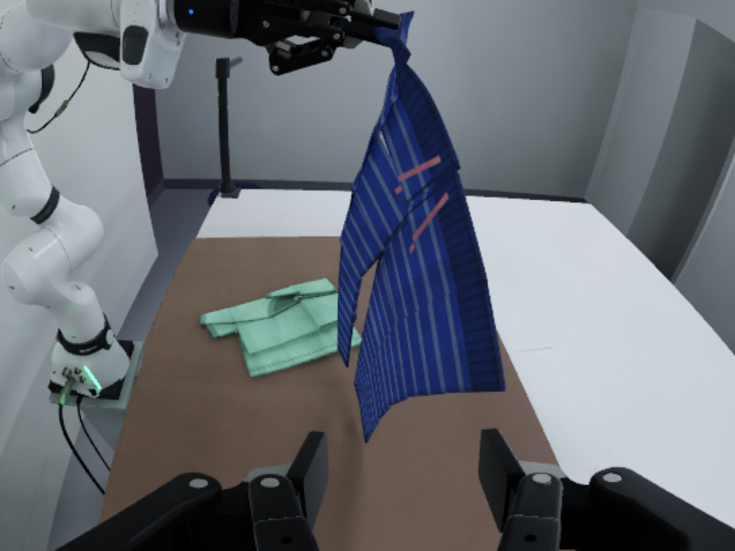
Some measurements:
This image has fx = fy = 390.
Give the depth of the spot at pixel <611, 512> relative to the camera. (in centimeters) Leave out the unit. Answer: 7.3
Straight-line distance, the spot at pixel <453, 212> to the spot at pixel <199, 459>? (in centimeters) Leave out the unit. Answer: 58.9
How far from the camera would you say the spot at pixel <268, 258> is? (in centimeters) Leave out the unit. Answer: 103.6
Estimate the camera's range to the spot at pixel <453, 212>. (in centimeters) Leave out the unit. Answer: 25.2
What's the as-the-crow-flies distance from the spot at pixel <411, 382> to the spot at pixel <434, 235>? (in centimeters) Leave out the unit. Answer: 13.9
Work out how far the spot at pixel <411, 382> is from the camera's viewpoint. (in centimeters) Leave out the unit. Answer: 33.9
